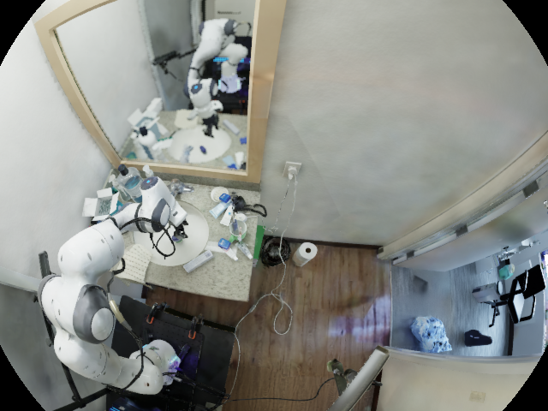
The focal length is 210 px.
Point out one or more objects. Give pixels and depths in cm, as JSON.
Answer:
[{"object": "cream patterned towel", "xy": [134, 255], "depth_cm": 85.9}, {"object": "long box", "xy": [204, 256], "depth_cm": 89.2}, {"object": "trash bin", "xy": [267, 260], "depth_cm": 157.5}]

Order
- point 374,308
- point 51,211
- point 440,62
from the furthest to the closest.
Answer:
point 374,308, point 51,211, point 440,62

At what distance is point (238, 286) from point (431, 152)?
1.025 meters

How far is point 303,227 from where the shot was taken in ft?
5.127

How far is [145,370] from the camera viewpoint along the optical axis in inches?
15.30

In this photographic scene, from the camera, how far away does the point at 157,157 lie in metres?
0.899

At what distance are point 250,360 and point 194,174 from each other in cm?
148.2

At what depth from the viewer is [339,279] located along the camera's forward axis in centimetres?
178.7

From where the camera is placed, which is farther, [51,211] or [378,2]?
[51,211]

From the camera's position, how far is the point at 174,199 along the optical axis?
27.71 inches

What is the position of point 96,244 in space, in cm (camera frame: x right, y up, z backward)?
(-36.6, -8.0, -32.4)

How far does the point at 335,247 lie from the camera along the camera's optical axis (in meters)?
1.921

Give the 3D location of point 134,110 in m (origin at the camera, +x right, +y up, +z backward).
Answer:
(-0.536, 0.365, -0.630)

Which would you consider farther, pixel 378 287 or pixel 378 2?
pixel 378 287

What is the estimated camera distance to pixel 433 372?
0.808 metres

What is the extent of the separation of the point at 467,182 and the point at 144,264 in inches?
68.44

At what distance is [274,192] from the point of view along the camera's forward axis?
3.711 ft

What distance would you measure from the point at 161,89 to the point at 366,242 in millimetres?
1904
